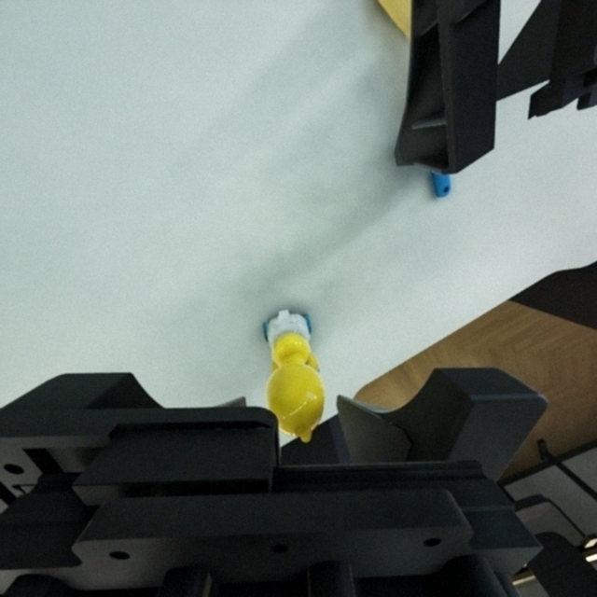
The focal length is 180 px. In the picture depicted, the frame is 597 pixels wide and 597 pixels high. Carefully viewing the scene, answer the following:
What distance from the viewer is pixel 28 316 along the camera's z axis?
18.7 centimetres

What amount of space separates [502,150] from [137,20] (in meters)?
0.317

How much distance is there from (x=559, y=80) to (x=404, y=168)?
11.4cm

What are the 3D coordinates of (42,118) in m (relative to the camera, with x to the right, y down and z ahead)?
(-0.191, -0.134, 0.131)

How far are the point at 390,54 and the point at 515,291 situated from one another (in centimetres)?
31.3

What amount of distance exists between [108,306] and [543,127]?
476 mm

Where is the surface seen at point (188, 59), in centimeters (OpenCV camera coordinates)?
(-7.9, -17.3, 12.7)

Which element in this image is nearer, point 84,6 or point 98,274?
point 84,6

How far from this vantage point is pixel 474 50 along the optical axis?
6.9 cm

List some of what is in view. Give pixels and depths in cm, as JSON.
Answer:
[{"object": "yellow duck toy", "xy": [301, 391], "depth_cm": 13.0}]

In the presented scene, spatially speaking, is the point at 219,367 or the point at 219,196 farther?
the point at 219,367

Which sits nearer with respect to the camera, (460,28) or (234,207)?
(460,28)

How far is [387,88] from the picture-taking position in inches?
5.73

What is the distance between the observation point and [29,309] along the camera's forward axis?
0.603ft

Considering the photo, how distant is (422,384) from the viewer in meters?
1.494

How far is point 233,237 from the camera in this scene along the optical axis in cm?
17.8

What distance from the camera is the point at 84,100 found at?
13.0cm

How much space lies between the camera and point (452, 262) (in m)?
0.217
